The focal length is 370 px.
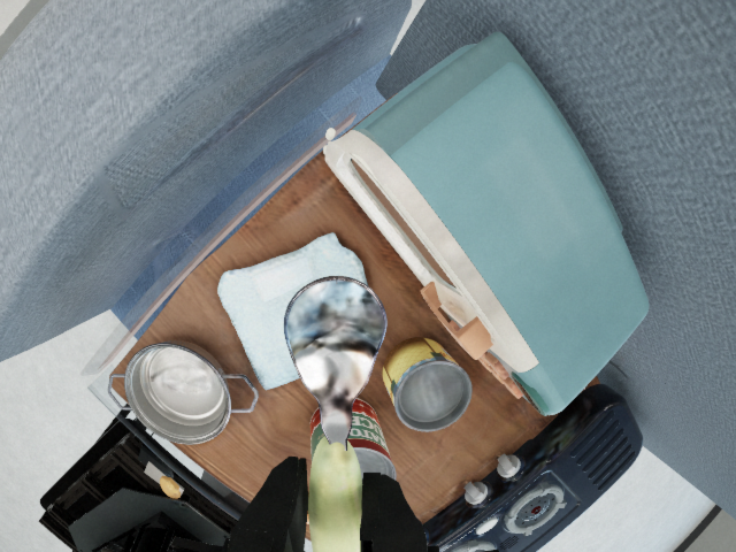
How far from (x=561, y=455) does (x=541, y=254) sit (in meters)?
0.303

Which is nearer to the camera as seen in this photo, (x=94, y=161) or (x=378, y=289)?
(x=94, y=161)

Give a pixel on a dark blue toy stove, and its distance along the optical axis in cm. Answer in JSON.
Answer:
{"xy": [582, 450], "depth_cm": 35.2}

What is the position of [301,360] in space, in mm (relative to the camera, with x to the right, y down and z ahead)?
(-21, 27, 114)

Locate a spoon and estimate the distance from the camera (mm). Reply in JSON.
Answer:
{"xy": [337, 334], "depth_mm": 117}

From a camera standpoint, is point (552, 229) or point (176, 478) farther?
point (176, 478)

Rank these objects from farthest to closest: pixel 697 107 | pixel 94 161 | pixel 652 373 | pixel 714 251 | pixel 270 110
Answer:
pixel 270 110, pixel 652 373, pixel 94 161, pixel 714 251, pixel 697 107

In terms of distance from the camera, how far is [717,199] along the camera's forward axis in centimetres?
11.9

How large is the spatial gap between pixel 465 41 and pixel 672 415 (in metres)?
0.428

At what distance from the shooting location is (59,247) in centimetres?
23.7

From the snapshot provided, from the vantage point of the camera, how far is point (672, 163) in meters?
0.134

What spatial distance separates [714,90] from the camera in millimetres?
86

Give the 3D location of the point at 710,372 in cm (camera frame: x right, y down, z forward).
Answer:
(26.7, 7.5, 19.7)

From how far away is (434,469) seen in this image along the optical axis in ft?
1.216

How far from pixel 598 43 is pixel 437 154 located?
9.6cm

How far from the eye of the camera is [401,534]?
8.7cm

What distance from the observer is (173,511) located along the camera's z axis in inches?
14.14

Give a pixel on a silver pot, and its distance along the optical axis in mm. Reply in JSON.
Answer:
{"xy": [173, 381], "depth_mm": 306}

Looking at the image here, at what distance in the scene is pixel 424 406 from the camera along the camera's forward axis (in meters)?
0.296

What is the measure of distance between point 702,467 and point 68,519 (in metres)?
0.916
